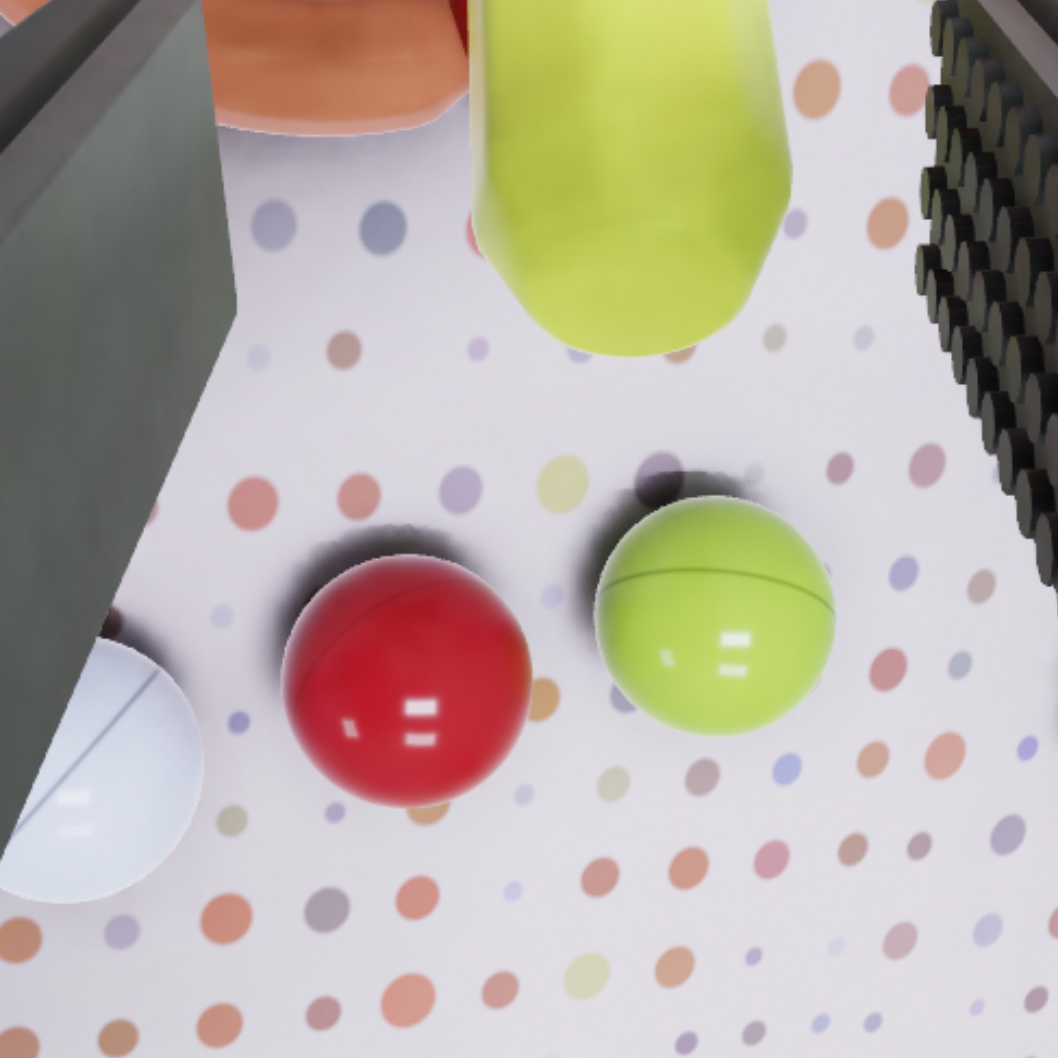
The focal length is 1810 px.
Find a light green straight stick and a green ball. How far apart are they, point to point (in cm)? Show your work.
Light green straight stick: pixel (574, 203), depth ≈ 9.8 cm
Green ball: pixel (678, 609), depth ≈ 24.7 cm
Difference in the image plane ≈ 4.1 cm
Depth difference = 24.7 − 9.8 = 14.9 cm
Distance = √(difference in the image plane² + depth difference²) = √(4.1² + 14.9²) = 15.5 cm
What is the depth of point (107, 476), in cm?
8.2
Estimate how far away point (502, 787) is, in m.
0.283
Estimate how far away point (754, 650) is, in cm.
24.6
